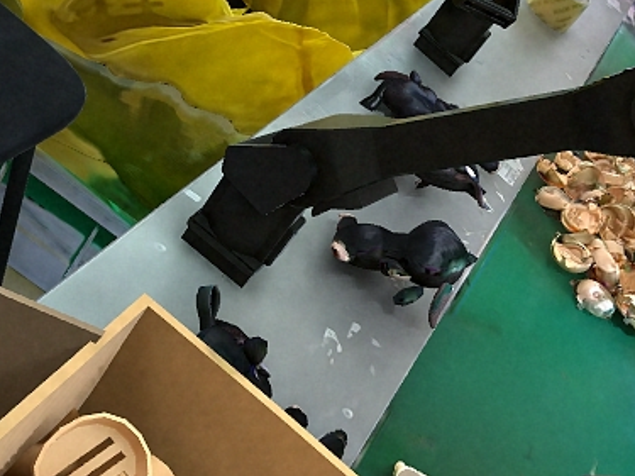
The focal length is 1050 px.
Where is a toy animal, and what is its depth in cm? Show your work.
Location: (441, 263)
Edge pixels: (341, 213), (452, 284)
Span in the image = sqrt((452 - 341)^2 + (284 - 213)^2) = 132 px
True span: about 12.1 cm
Depth = focal length * true span / span in the image = 1050 * 12.1 / 132 = 96.2 cm
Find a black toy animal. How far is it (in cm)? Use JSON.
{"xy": [398, 97], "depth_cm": 112.4}
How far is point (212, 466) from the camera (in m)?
0.600
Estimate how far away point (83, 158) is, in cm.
160.7
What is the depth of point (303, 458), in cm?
57.5
